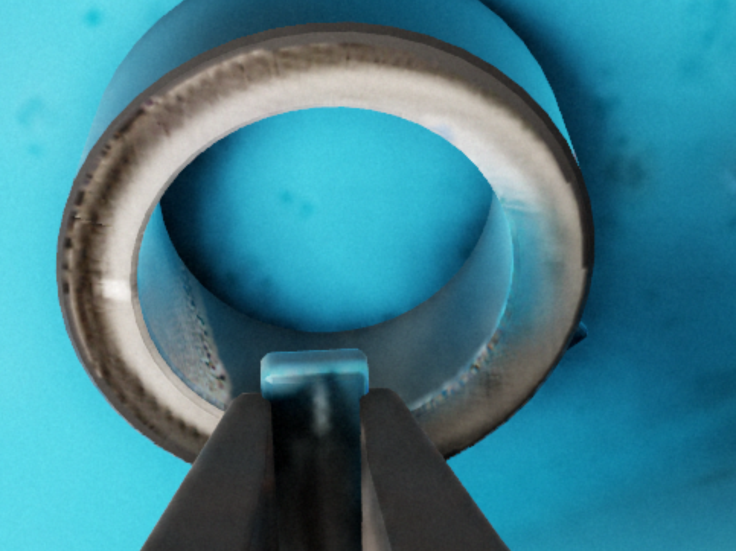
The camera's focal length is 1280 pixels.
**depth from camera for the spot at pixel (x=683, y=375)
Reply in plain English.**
Along the camera's viewing axis, the spot at pixel (x=683, y=375) is 153mm out.

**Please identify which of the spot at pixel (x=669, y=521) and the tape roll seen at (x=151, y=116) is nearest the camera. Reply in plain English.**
Depth-wise, of the spot at pixel (x=669, y=521) and the tape roll seen at (x=151, y=116), the nearer is the tape roll seen at (x=151, y=116).

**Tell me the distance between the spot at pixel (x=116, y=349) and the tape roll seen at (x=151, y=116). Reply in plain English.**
The spot at pixel (x=116, y=349) and the tape roll seen at (x=151, y=116) sit about 25mm from each other.

